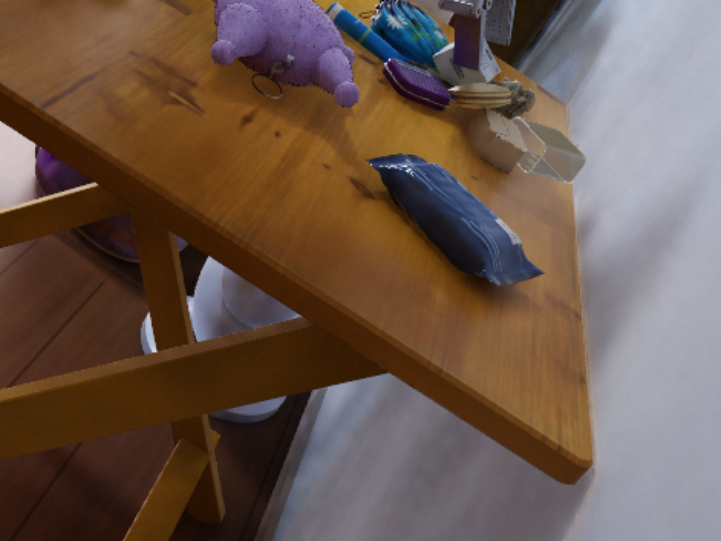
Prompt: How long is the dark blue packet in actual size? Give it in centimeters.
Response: 11.6

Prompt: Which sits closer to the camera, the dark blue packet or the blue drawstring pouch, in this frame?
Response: dark blue packet

